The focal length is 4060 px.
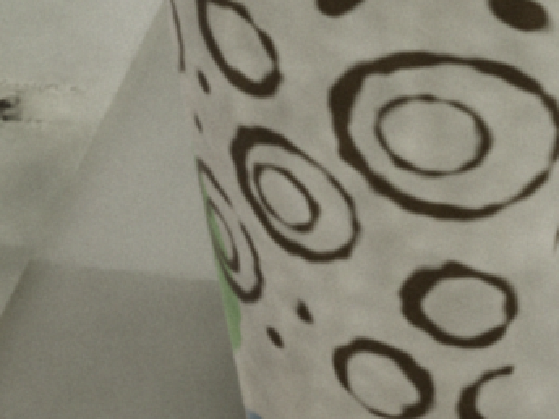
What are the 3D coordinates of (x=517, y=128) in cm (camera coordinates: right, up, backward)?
(2.4, 0.8, -41.7)

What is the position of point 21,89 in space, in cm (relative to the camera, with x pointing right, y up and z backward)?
(-3.5, 1.7, -55.9)

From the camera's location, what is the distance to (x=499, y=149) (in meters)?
0.42

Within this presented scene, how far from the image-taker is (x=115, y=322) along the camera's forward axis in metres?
0.52

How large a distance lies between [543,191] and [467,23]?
2.5 cm

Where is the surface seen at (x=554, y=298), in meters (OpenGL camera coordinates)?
(0.029, -0.010, -0.436)

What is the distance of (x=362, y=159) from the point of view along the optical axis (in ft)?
1.39

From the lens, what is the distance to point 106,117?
1.827 ft

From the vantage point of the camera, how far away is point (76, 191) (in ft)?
1.79

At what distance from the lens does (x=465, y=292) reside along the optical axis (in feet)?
1.43

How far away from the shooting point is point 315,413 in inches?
18.12

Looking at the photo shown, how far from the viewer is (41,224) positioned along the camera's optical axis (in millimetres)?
537

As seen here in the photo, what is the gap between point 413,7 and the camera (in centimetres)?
40.7

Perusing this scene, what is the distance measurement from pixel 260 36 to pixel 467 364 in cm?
4.7
